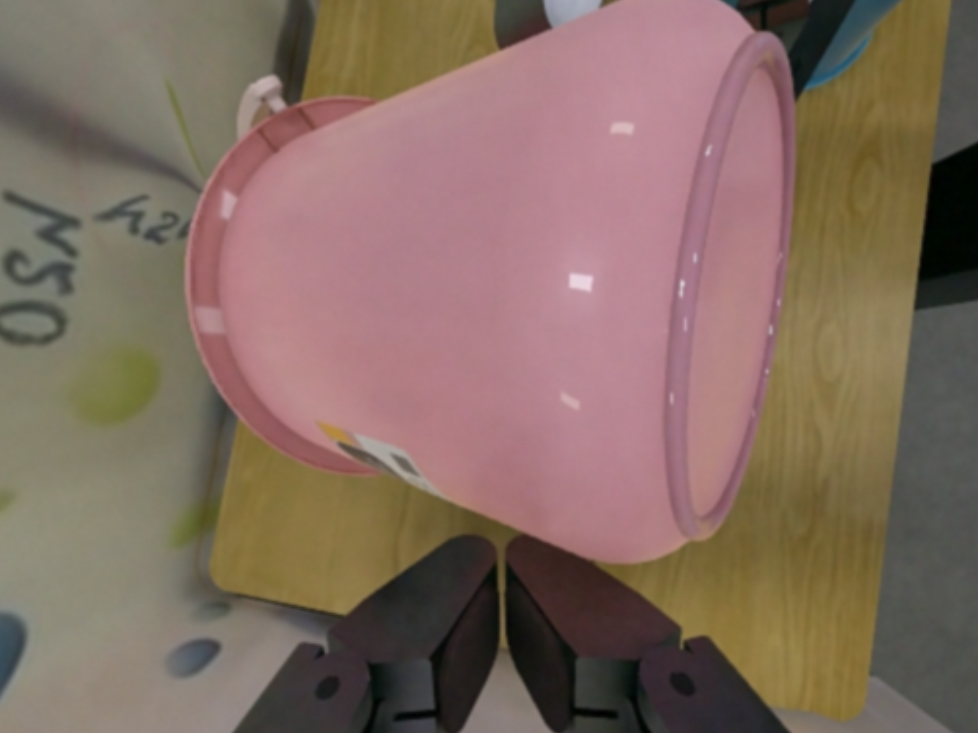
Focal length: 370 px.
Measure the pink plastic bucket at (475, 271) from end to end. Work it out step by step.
Real span: about 23.7 cm
Edges: (216, 168), (781, 309)
Span in pixels = sqrt((781 - 216)^2 + (309 - 168)^2) = 582 px
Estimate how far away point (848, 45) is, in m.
0.32
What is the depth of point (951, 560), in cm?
107.4
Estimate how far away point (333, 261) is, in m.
0.10
